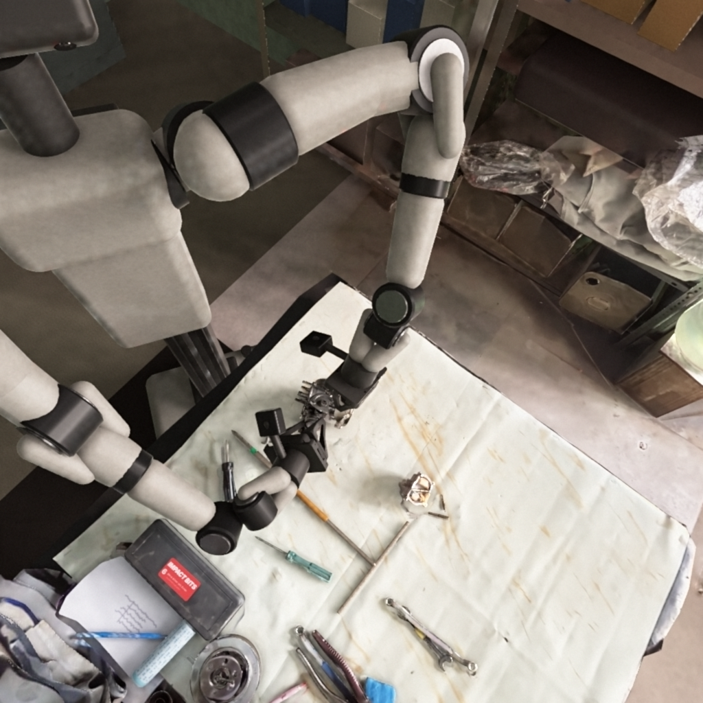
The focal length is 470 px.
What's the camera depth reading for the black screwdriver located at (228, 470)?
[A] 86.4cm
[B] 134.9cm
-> [A] 86.4cm
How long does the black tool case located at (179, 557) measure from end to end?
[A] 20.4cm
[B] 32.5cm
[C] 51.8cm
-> [A] 20.4cm
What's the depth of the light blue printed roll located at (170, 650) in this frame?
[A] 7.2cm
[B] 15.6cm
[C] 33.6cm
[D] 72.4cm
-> [D] 72.4cm
